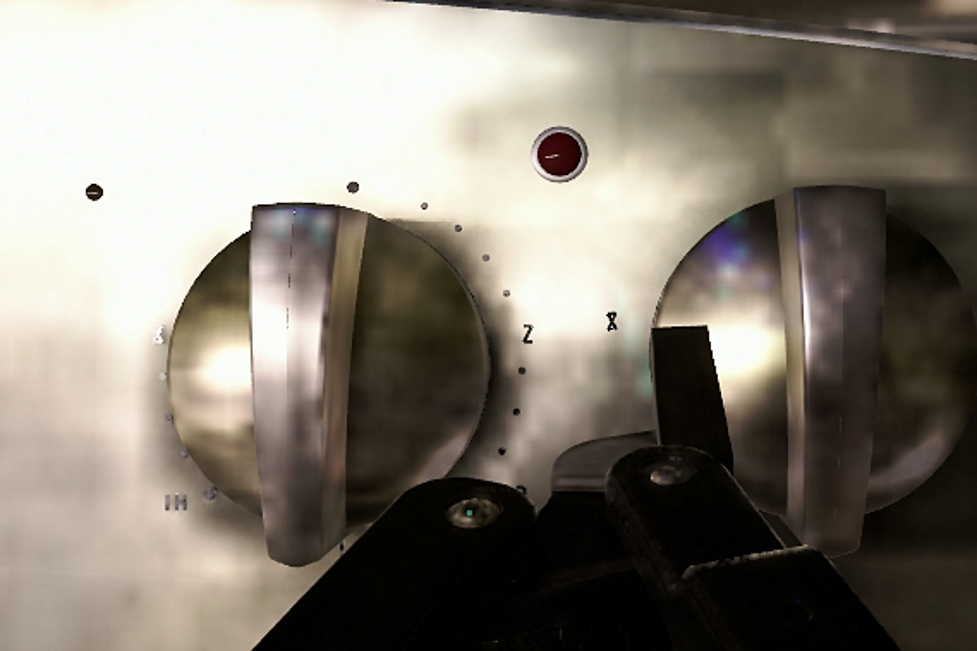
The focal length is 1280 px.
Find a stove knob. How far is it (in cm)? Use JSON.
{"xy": [267, 370], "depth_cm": 18.0}
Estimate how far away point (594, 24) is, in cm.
22.0
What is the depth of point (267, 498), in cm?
18.2
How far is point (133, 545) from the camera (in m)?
0.22
